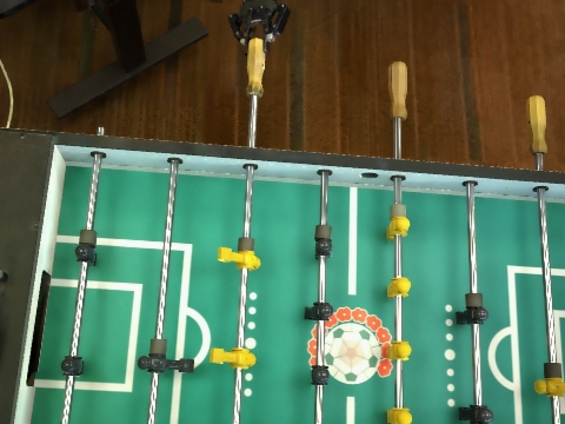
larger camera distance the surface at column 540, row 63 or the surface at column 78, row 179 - The surface at column 540, row 63
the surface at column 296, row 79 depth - 2.30 metres
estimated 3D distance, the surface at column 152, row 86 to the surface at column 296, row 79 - 0.49 metres
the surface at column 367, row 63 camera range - 2.35 metres
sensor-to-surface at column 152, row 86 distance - 2.23 metres
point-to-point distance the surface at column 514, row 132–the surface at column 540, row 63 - 0.30 metres
